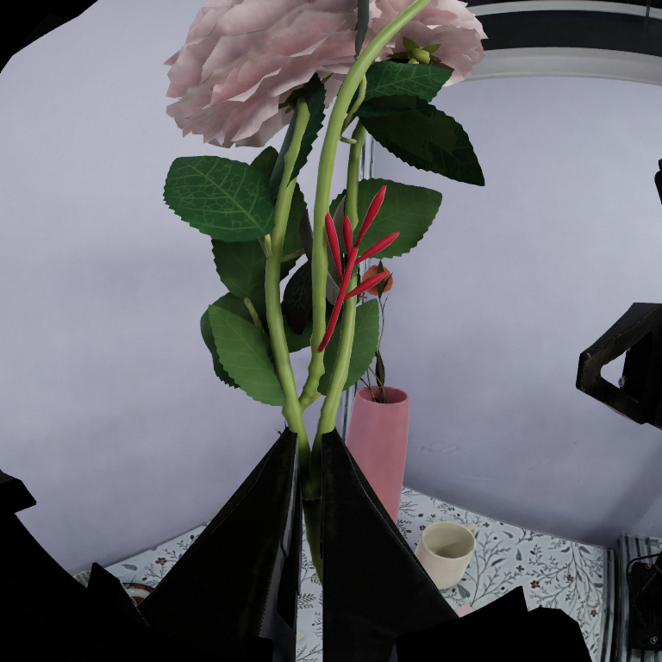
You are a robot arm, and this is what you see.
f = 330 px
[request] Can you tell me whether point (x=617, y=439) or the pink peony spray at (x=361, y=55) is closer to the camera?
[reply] the pink peony spray at (x=361, y=55)
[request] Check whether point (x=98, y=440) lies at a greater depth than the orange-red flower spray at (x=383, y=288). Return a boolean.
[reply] false
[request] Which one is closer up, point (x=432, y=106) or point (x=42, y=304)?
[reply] point (x=432, y=106)
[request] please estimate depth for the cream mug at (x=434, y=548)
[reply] 18.5 in
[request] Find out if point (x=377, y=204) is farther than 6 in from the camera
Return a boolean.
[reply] false
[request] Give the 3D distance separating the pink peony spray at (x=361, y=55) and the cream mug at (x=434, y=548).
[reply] 24.9 in
